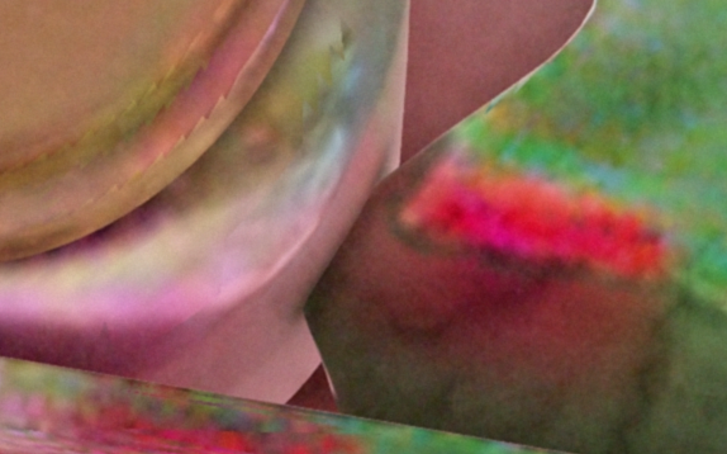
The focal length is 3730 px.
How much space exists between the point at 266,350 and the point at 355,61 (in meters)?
0.05

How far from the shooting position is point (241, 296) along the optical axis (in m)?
0.40

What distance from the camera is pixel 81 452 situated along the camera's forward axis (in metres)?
0.38

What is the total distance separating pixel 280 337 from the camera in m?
0.43

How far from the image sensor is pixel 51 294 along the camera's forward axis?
0.39m

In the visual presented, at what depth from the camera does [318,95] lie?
388 mm

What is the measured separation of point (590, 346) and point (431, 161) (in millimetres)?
29

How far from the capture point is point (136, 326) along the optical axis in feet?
1.28

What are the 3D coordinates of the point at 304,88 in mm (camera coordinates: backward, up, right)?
(-386, 14, -6)

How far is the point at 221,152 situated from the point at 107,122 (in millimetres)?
25

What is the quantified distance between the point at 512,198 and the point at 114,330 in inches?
2.18

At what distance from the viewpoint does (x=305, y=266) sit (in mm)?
411

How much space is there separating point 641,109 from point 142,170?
7.6cm

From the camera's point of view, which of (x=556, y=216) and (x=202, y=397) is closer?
(x=202, y=397)

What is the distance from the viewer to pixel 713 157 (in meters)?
0.42

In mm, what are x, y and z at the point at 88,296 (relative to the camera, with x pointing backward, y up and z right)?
(-386, -7, -28)

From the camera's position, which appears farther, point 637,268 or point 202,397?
point 637,268

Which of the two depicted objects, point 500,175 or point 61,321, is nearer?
point 61,321

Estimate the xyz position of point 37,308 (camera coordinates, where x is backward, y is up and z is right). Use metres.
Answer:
(-0.386, -0.008, -0.034)

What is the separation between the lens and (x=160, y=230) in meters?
0.38
